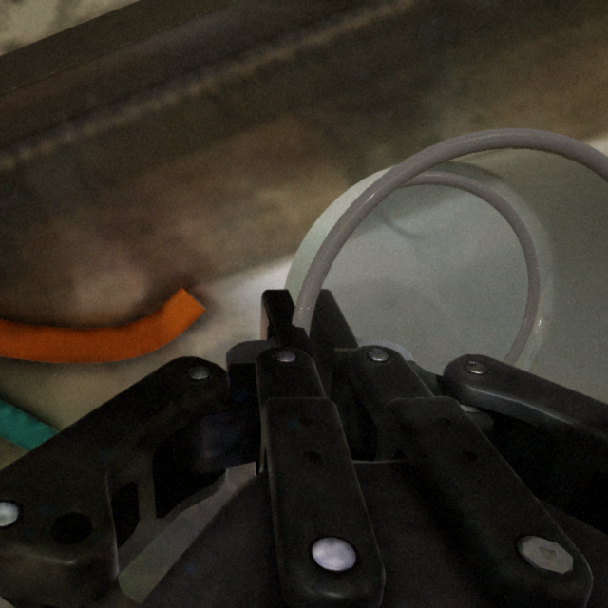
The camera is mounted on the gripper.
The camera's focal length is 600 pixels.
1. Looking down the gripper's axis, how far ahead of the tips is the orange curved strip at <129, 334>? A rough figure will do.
4 inches
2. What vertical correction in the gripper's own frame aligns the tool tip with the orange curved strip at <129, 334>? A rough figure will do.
down 2 inches
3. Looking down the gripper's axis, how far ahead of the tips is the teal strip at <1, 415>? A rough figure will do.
3 inches
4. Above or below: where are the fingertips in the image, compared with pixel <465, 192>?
below
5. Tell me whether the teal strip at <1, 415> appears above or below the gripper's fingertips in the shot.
below
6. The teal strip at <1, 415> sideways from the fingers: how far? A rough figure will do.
left 5 inches
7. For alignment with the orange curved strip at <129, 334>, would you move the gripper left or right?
left
